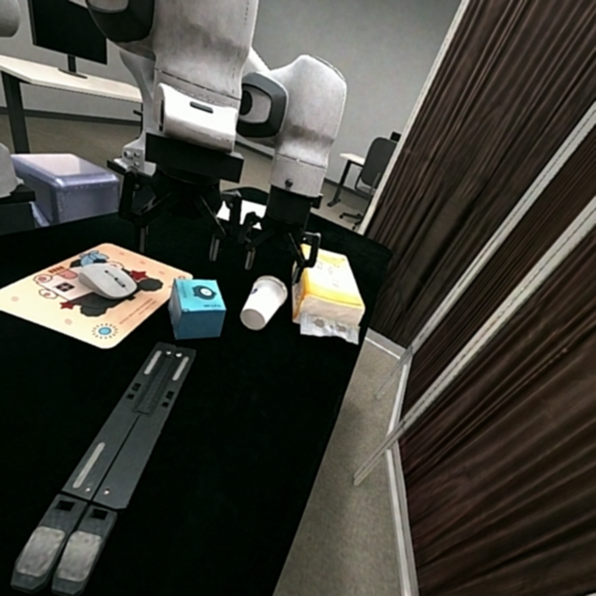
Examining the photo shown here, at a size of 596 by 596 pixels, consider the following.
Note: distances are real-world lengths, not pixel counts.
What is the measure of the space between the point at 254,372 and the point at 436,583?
24.95 inches

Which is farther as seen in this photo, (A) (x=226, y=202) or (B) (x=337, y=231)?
(B) (x=337, y=231)

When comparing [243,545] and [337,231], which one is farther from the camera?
[337,231]

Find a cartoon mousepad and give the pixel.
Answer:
[154, 279]

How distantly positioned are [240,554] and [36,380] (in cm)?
31.7

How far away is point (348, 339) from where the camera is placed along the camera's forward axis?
1.865 ft

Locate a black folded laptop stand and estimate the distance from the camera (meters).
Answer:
(154,384), 0.403 meters

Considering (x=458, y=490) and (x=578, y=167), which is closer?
(x=458, y=490)

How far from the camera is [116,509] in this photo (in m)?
0.28

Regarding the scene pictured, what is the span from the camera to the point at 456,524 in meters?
0.65

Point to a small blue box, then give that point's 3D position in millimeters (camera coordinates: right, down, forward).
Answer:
(188, 308), at (-173, 16, 472)

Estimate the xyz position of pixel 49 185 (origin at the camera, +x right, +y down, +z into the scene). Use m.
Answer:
(-0.643, -0.290, 0.775)

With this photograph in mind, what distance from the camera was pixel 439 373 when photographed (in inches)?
37.20

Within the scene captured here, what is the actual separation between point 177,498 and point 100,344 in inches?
9.84

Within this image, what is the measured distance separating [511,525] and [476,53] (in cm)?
127.3

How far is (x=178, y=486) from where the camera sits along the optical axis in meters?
0.33

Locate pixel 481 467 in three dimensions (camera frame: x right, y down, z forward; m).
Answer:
(0.394, 0.364, 0.645)

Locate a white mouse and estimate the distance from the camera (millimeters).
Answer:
[109, 282], 520 millimeters

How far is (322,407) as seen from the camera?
478 millimetres

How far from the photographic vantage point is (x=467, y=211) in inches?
43.85

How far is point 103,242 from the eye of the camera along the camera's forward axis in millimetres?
657

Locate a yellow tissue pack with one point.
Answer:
[330, 298]

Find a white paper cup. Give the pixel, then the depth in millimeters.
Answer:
(251, 316), 559 millimeters
